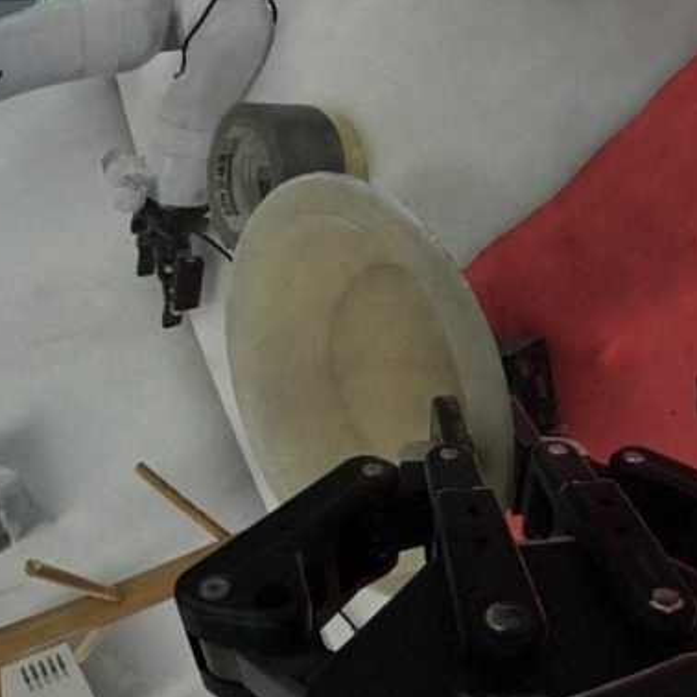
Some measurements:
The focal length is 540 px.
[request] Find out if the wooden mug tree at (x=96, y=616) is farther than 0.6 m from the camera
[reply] No.
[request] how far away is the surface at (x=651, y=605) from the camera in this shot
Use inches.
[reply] Maybe 2.5 in.
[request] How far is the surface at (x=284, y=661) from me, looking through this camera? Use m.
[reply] Estimated at 0.076 m.
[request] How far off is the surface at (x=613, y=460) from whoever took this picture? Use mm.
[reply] That's 116 mm.
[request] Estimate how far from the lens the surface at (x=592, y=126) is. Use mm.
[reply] Looks like 228 mm.
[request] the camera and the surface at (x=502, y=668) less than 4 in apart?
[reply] Yes.
